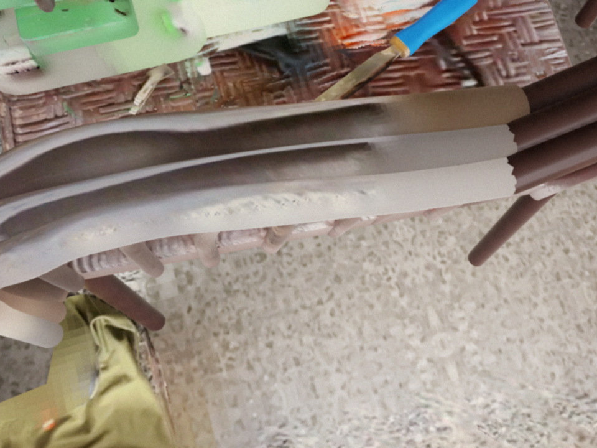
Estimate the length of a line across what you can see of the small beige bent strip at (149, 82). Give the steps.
Actual span ≈ 4.0 cm
Endpoints: (135, 97), (167, 65)
Span in pixels = √((167 - 135)² + (97 - 65)²) = 45 px
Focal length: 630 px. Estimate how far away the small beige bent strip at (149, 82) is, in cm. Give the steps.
Distance = focal length × actual span / span in pixels = 630 × 4.0 / 45 = 56.0 cm
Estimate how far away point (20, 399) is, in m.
0.766
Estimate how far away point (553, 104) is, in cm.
31.1
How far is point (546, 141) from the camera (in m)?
0.306
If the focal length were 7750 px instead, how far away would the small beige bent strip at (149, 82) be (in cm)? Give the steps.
Distance = focal length × actual span / span in pixels = 7750 × 4.0 / 45 = 688.9 cm
